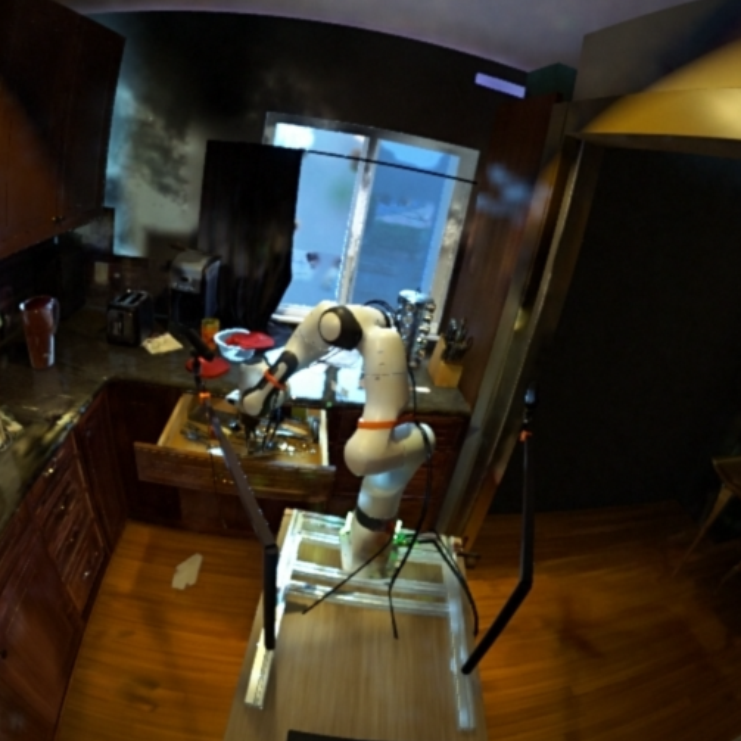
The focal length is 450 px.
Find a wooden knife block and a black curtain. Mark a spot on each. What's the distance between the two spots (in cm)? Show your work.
Wooden knife block: at (454, 345), depth: about 187.3 cm
Black curtain: at (254, 224), depth: about 191.6 cm
Difference across the image: about 104.4 cm
Depth difference = 191.6 - 187.3 = 4.3 cm
Distance = sqrt(difference across the image^2 + depth difference^2) = sqrt(104.4^2 + 4.3^2) = 104.5 cm
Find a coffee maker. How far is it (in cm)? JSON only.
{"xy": [196, 305], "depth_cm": 187.8}
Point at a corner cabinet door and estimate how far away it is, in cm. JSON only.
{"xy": [106, 492], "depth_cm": 153.9}
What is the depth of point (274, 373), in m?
1.200
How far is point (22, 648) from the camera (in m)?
0.736
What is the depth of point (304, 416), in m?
1.783
